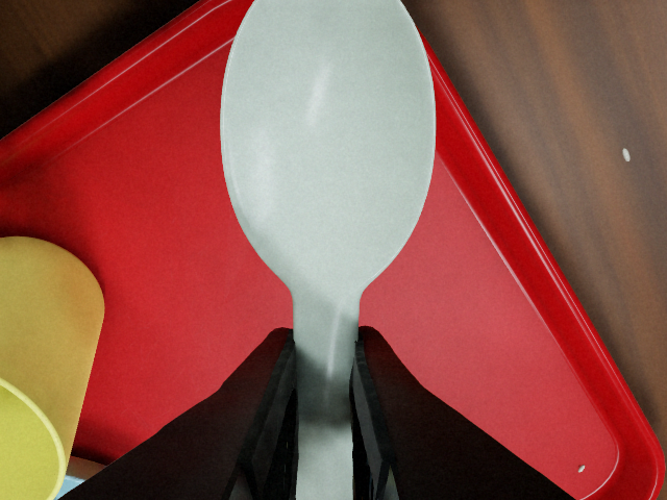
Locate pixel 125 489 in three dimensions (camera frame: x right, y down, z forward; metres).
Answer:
(-0.022, 0.025, 0.080)

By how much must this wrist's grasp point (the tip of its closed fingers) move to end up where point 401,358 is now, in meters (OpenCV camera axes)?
(0.031, 0.026, 0.170)

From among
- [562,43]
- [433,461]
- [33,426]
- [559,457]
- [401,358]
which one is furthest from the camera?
[559,457]

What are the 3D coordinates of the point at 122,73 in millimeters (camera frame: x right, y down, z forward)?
(-67, -56, 240)

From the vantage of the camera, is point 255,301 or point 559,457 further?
point 559,457

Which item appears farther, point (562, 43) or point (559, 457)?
point (559, 457)

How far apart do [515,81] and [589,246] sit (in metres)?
0.076

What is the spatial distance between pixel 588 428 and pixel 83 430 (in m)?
0.228

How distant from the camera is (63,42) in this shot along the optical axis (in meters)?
0.255

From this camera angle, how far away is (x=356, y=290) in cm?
12.9

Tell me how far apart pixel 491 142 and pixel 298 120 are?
16.5 cm

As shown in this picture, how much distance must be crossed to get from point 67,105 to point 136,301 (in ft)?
0.295

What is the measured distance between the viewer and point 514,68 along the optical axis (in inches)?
10.17

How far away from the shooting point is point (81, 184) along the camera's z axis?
10.90 inches

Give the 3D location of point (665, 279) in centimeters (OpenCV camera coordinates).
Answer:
(13.4, 1.2, 30.2)

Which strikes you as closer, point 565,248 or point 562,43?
point 562,43

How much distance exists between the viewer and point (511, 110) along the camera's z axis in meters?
0.266

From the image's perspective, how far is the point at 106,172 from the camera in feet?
0.900

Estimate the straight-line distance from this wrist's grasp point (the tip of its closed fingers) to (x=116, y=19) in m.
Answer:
0.158

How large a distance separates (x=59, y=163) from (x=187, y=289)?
68mm

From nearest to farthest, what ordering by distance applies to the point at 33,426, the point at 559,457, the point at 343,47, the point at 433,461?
1. the point at 433,461
2. the point at 343,47
3. the point at 33,426
4. the point at 559,457

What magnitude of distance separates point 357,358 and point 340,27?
0.052 m

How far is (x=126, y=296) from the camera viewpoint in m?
0.302

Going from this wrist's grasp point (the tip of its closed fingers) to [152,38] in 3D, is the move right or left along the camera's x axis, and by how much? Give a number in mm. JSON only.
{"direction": "left", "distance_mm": 55}

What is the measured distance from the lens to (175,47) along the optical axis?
0.783 feet

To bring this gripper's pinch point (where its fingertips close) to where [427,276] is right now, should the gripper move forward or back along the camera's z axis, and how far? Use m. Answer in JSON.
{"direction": "forward", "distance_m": 0.149}

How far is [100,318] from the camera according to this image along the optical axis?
290 mm
